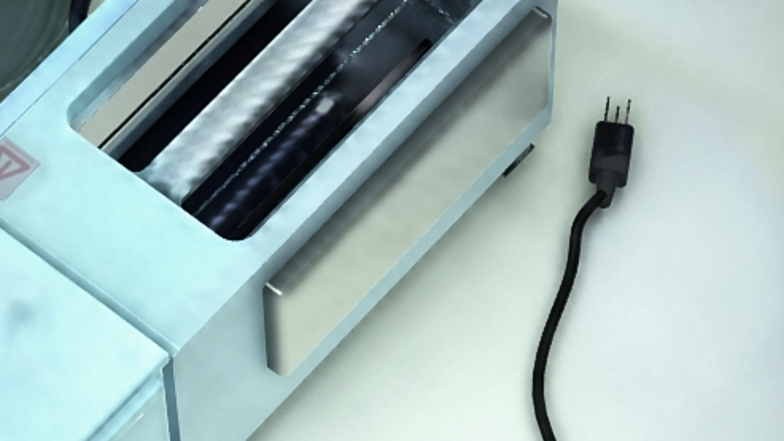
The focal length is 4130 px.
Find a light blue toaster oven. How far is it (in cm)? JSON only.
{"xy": [61, 343], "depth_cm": 216.0}
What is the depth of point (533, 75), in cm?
230.7
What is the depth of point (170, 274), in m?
2.18
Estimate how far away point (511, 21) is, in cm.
226.4
